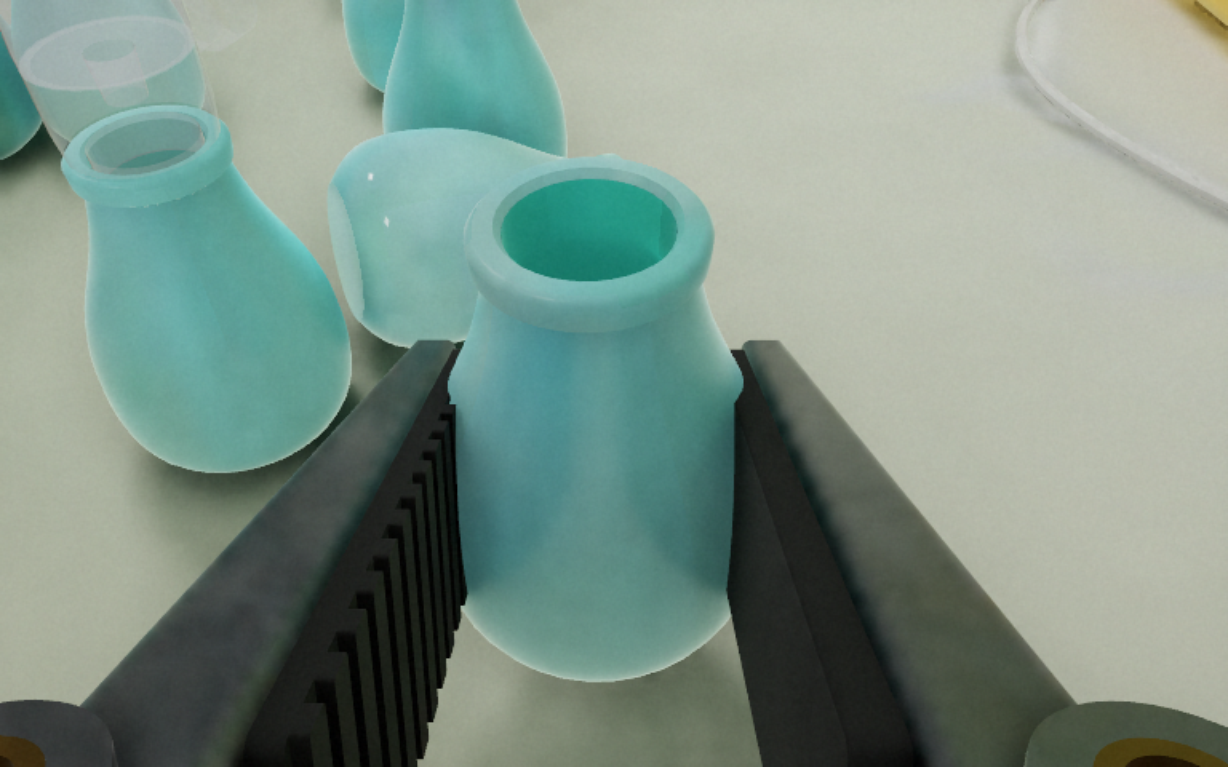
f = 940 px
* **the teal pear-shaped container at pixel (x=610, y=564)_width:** 25 mm.
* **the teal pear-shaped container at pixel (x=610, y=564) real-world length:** 51 mm.
